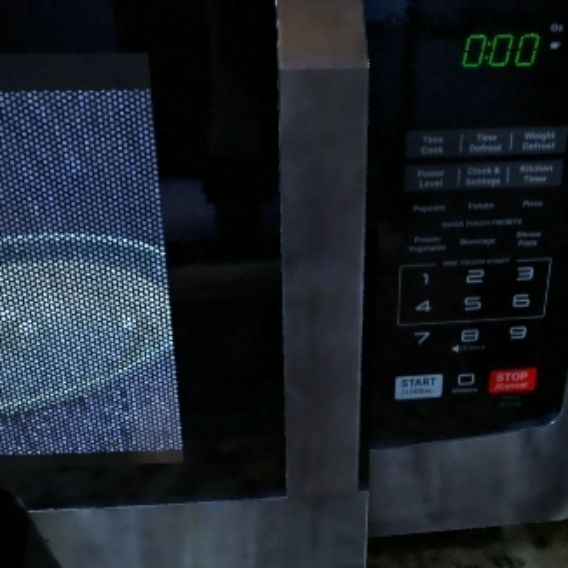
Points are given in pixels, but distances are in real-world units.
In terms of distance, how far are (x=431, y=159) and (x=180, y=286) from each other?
0.100 metres

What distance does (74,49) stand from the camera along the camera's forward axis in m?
0.237

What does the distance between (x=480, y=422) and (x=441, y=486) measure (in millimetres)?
34

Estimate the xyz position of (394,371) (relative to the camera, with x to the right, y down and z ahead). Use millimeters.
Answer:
(45, 36, 313)

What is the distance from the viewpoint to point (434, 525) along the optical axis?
0.343 metres

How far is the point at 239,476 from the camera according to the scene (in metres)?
0.297

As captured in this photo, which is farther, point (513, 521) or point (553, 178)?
point (513, 521)

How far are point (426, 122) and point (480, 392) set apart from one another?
0.378 ft

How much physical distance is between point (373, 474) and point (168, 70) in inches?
7.31

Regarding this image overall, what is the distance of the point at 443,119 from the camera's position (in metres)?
0.276

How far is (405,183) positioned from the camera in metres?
0.284

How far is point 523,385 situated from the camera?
1.054 ft

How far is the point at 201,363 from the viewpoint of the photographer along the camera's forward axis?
278 millimetres

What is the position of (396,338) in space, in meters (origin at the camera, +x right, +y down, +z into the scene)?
(0.045, 0.022, 0.308)

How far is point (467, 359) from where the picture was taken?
12.36 inches

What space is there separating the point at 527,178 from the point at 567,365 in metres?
0.083

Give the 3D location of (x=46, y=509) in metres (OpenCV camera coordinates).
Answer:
(-0.091, 0.087, 0.300)

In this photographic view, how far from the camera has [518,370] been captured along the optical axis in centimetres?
31.8

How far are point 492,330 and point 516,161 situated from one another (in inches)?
2.68
